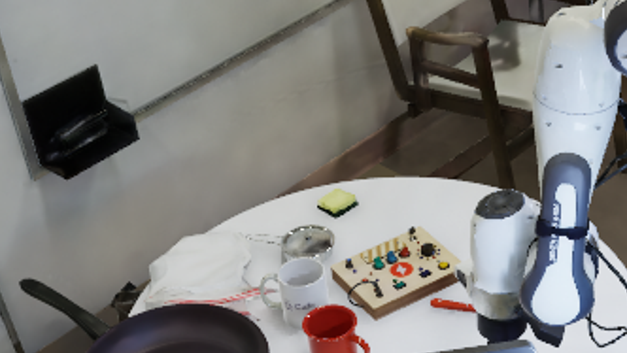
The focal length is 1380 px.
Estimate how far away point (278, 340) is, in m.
2.377
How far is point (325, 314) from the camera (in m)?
2.320
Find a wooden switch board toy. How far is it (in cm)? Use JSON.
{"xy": [408, 267], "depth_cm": 247.0}
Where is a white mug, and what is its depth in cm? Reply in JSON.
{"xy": [293, 284], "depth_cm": 241.6}
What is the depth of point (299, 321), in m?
2.382
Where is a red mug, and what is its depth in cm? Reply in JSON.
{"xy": [327, 333], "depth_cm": 234.7}
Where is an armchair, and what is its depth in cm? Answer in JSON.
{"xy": [491, 95], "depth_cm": 340.8}
